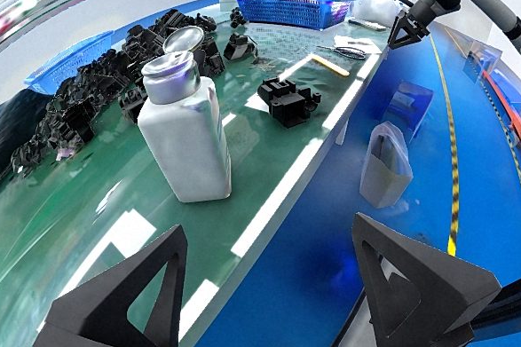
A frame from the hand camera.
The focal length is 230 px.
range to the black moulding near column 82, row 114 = 264 millimetres.
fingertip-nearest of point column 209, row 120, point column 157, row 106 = Point column 209, row 120.
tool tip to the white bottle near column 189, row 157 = 92 millimetres.
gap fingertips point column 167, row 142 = 99 millimetres.
